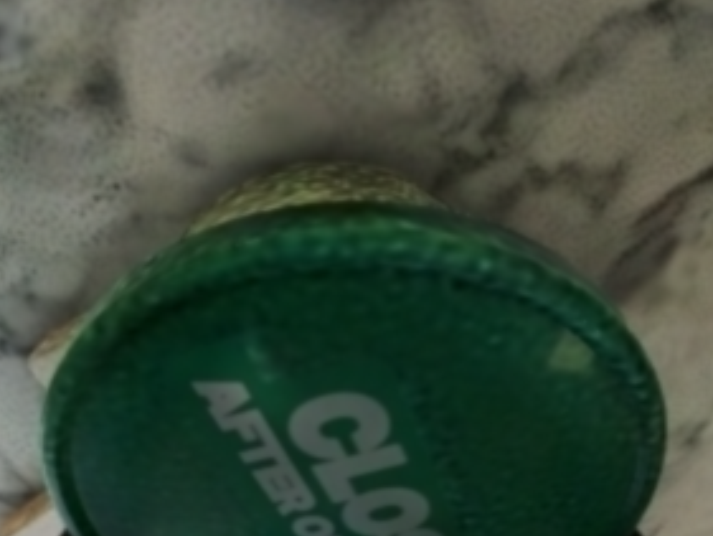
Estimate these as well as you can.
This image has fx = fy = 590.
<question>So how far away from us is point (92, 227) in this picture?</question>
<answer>Approximately 13.4cm.</answer>
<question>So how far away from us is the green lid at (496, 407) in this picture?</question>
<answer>Approximately 6.5cm.</answer>
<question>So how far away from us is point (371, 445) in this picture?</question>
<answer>Approximately 6.7cm.</answer>
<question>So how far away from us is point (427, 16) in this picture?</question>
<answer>Approximately 11.6cm.</answer>
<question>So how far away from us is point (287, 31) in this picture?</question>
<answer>Approximately 11.7cm.</answer>
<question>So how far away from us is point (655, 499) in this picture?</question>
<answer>Approximately 18.6cm.</answer>
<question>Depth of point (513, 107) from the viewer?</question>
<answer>Approximately 12.5cm.</answer>
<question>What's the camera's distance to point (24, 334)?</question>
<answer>Approximately 14.6cm.</answer>
